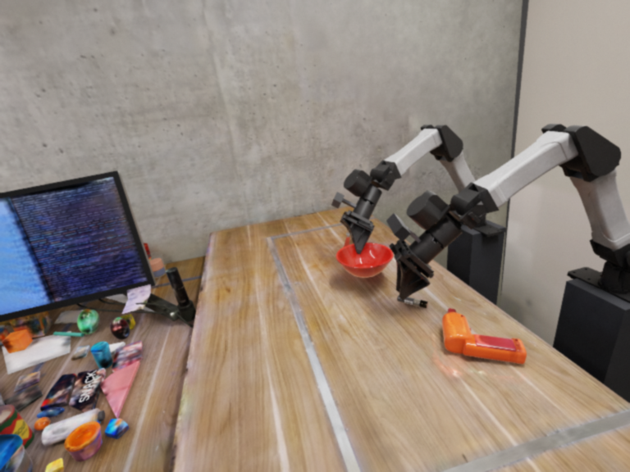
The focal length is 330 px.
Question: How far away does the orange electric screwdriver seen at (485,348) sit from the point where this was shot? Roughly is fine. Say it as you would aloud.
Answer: twenty-five inches

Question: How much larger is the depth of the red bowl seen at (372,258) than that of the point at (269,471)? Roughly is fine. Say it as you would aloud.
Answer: nineteen inches

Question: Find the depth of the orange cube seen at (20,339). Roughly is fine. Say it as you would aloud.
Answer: forty-one inches

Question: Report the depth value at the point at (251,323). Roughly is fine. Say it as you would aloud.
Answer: thirty-three inches

